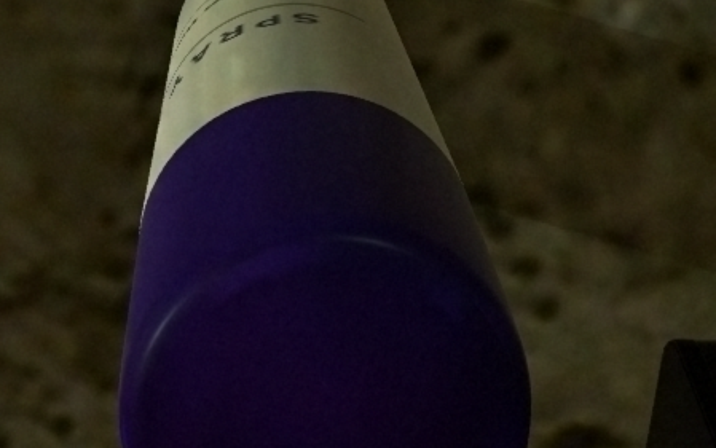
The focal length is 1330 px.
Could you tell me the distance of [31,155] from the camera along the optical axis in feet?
0.730

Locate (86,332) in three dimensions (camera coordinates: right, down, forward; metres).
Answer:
(-0.049, 0.020, 0.237)

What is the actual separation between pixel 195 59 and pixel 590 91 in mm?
85

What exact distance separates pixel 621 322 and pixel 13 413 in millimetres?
112

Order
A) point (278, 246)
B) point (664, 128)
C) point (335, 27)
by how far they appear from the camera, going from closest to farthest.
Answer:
point (278, 246) → point (335, 27) → point (664, 128)

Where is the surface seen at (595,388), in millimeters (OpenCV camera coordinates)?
(43, 30, 246)

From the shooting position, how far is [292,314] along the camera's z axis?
103 millimetres

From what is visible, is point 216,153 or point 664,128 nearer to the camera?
point 216,153

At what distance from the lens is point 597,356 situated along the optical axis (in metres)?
0.243

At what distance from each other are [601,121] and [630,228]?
0.068 ft

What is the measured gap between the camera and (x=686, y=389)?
0.367 ft

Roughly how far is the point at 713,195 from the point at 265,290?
146 mm

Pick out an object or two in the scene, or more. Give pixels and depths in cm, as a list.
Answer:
- white cylindrical container [295, 43]: 14.8 cm

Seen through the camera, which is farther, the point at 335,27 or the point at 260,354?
the point at 335,27

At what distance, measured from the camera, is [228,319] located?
0.102 meters

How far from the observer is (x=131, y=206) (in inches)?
8.94

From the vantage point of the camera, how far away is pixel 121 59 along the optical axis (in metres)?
0.216

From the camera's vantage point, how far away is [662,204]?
231 millimetres
